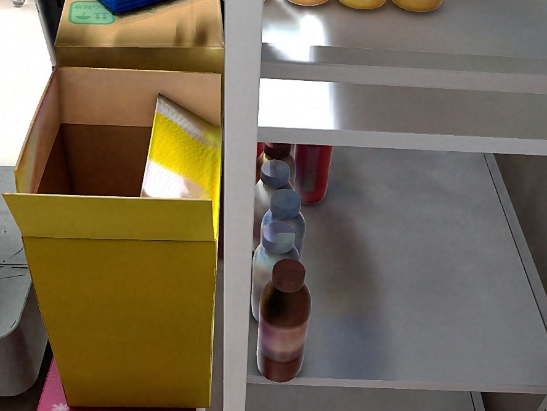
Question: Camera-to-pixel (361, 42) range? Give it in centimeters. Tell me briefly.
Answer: Around 77cm.

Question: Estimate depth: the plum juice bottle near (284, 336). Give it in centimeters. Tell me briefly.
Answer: Approximately 84cm.

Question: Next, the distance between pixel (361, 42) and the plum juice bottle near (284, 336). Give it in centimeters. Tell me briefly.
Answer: I'd say 37cm.

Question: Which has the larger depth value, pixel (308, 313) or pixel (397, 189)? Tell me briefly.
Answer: I'd go with pixel (397, 189).

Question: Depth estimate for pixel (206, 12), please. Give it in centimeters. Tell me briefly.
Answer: Looks like 89cm.

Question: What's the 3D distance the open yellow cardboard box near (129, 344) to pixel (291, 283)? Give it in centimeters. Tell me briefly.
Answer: The distance is about 23cm.

